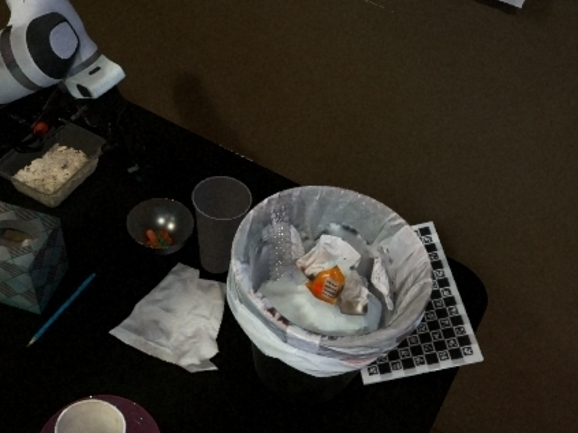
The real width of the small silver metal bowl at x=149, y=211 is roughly 12.1 centimeters.
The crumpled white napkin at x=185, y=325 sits 112.7 centimeters from the camera.
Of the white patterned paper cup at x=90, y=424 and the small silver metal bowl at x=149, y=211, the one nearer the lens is the white patterned paper cup.
